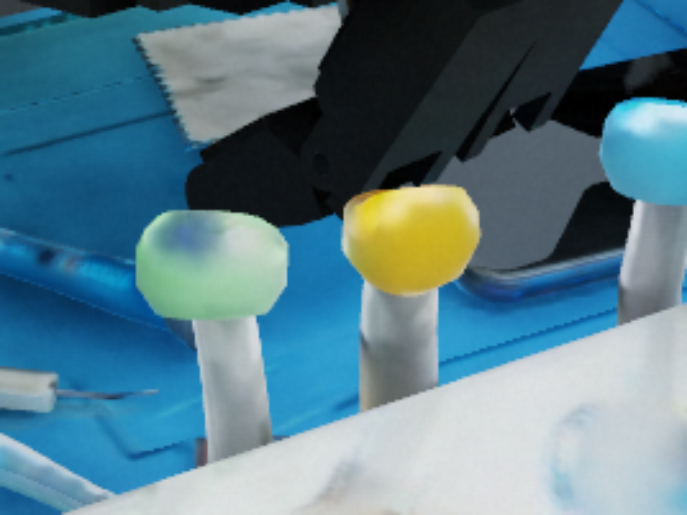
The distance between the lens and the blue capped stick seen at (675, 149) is 284 millimeters.
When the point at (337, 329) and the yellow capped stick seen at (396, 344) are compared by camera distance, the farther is the point at (337, 329).
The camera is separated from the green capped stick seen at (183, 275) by 261 millimeters.
